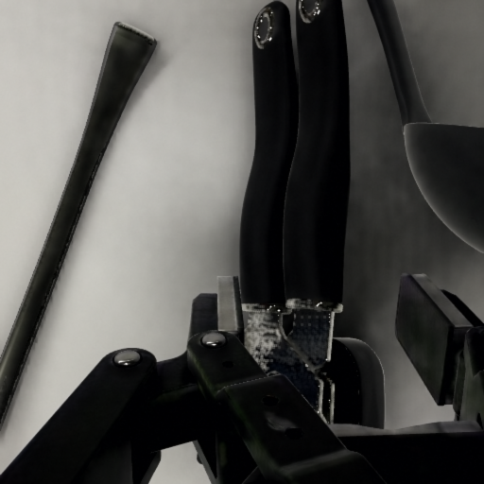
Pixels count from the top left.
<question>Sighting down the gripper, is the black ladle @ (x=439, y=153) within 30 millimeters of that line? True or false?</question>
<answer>false</answer>
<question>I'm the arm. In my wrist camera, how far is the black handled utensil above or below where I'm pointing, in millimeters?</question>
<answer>up: 29</answer>
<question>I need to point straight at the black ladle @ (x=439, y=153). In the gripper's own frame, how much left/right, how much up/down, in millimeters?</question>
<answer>right: 36, up: 45</answer>
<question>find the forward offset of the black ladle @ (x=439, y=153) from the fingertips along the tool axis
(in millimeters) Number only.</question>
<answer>7</answer>
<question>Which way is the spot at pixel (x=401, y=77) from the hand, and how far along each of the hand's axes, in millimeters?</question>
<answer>right: 40, up: 64, forward: 62</answer>
